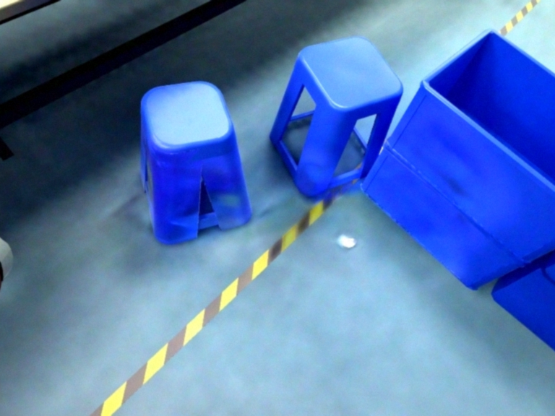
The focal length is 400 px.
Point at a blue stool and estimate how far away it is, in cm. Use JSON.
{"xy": [184, 119], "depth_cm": 109.5}
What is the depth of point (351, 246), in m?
1.506
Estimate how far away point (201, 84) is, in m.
1.158
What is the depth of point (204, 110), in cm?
112.1
